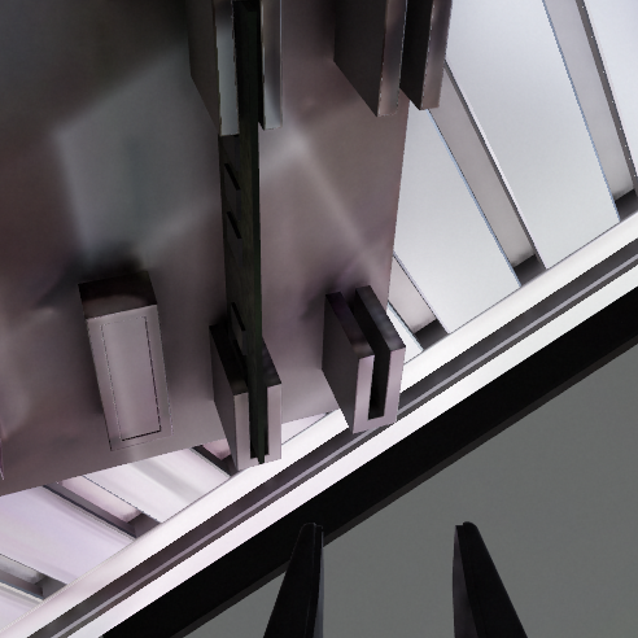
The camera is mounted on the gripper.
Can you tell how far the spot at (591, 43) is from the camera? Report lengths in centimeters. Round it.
Estimated at 23 centimeters.
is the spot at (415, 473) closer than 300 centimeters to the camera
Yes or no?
Yes
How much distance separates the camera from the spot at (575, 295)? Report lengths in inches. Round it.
12 inches or so.
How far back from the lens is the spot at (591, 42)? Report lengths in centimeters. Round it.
It's about 23 centimeters away.
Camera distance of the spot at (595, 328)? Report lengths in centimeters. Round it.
About 164 centimeters from the camera.
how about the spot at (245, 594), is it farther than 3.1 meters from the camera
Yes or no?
No
